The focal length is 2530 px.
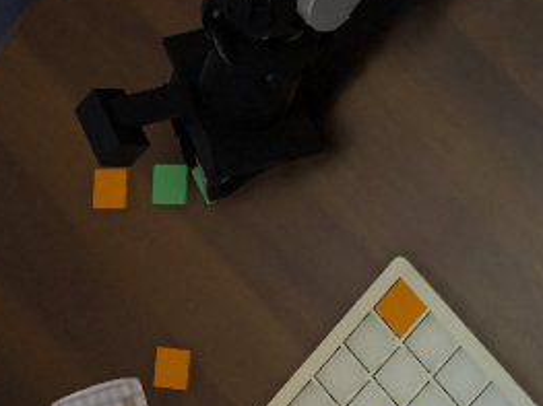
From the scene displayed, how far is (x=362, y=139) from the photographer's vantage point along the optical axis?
158.3cm

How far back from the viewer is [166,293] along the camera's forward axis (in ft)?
5.425

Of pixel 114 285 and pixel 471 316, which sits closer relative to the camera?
pixel 471 316

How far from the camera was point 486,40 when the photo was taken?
1.542m

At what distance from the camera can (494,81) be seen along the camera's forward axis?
1.537 metres

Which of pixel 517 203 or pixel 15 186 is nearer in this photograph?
pixel 517 203

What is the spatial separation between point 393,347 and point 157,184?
208 millimetres

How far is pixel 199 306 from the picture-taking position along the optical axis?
1639 mm

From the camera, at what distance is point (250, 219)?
162.3 centimetres

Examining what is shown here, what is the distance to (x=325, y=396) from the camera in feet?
5.187

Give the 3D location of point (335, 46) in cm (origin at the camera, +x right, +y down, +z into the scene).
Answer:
(4.0, -9.9, 159.8)

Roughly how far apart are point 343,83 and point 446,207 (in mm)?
109

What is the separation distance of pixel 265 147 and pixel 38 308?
254 mm

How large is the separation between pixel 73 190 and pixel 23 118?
0.067 meters

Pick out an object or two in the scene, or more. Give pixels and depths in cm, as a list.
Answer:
- orange square tile (176, 371): 164.1 cm

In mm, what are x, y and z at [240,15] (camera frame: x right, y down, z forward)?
(-18, -107, 1442)

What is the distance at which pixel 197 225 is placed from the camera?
5.395ft

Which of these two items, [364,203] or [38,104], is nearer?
[364,203]
